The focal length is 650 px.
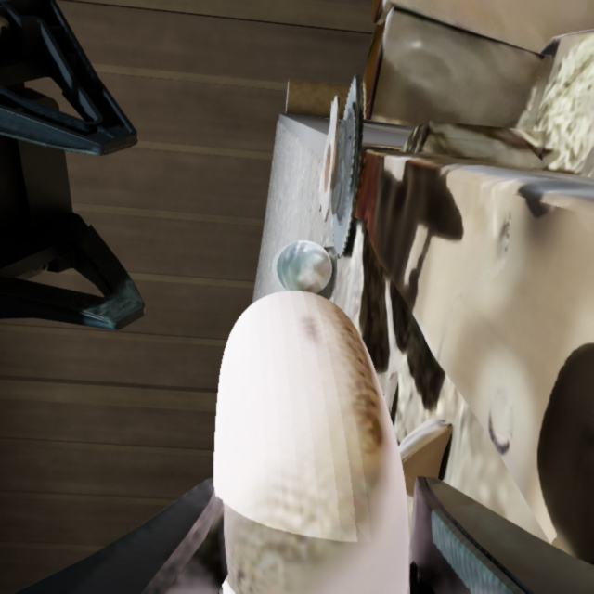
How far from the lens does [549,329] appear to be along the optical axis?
0.568 ft

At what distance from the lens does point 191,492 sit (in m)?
0.084

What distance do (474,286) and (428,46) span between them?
355mm

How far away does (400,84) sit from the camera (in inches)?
20.85

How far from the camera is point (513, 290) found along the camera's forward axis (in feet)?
0.651

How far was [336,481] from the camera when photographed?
0.073 metres

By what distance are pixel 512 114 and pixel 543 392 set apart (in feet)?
1.407

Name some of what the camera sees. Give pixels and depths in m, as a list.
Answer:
- pale pink rounded block (318,415): 0.078 m
- dark toothed blade (354,97): 0.624 m
- thin disc (325,197): 0.636 m

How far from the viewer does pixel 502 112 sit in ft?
1.785

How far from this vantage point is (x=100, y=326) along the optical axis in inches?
8.84

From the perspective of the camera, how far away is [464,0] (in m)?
0.529

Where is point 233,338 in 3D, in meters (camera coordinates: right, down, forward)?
(-0.010, 0.007, 0.103)

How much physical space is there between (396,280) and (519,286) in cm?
15.7

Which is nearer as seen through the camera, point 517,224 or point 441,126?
point 517,224

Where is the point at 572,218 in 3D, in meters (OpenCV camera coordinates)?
(0.071, -0.020, 0.167)

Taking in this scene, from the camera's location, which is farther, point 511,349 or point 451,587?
point 511,349

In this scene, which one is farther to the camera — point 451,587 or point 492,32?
point 492,32
